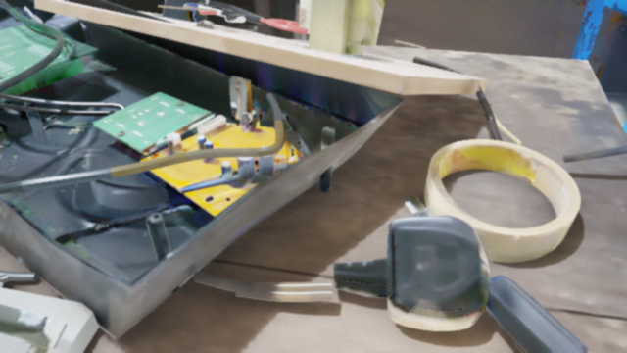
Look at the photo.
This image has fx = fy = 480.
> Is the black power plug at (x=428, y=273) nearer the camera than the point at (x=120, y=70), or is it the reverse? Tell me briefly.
Closer: the black power plug at (x=428, y=273)
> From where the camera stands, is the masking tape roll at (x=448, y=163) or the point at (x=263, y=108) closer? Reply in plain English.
The masking tape roll at (x=448, y=163), by the look of it.
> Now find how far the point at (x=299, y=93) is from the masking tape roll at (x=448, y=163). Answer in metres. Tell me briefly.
Approximately 0.112 metres.
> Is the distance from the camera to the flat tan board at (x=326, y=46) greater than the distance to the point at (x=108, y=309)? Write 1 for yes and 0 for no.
1
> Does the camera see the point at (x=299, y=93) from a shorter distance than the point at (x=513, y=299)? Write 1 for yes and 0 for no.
0
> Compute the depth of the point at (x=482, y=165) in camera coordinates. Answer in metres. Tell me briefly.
0.326 metres.
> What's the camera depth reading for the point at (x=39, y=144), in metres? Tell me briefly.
Roughly 0.349 metres from the viewpoint.
